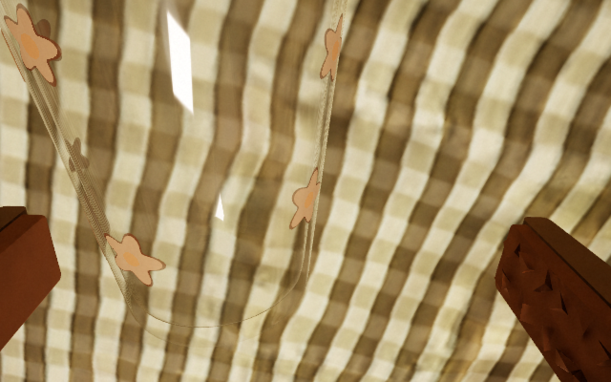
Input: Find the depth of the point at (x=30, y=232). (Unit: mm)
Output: 60 millimeters, roughly.
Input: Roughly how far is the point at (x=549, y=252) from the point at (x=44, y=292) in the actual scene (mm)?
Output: roughly 75 millimeters
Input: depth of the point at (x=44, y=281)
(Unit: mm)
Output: The depth is 63 millimeters.
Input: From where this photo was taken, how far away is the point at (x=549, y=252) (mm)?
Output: Maybe 58 millimeters.
